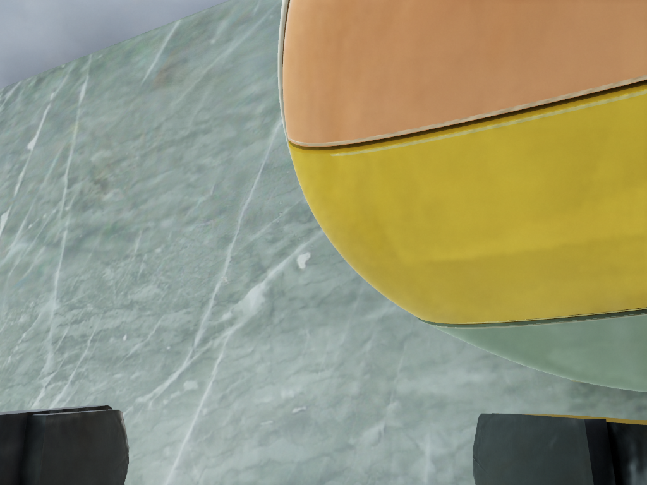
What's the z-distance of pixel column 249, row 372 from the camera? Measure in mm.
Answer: About 337 mm
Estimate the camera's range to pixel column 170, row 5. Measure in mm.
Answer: About 552 mm
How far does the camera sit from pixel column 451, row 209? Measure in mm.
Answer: About 144 mm
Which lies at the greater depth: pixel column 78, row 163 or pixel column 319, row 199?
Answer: Pixel column 78, row 163
